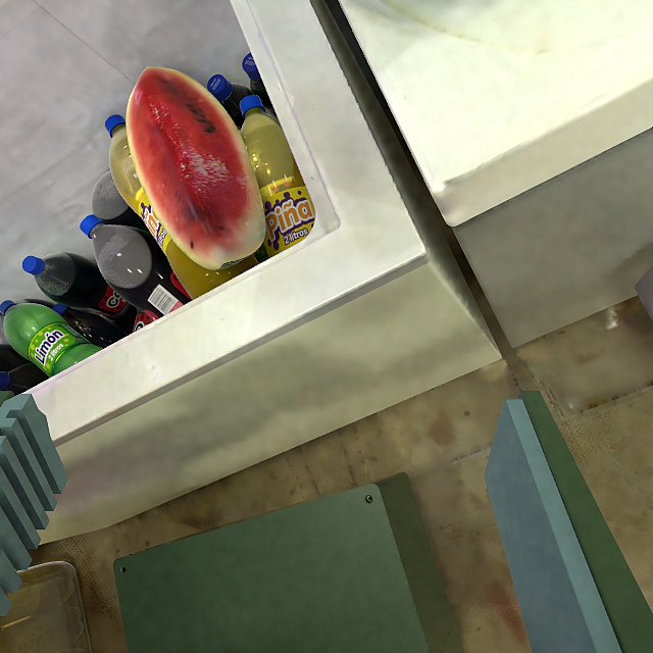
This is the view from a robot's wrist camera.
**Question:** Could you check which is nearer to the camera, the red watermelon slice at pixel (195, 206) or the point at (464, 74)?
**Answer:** point at (464, 74)

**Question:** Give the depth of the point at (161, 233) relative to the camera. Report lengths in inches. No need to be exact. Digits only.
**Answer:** 28

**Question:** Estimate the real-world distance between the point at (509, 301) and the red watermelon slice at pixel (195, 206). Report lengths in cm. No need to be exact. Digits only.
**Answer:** 36

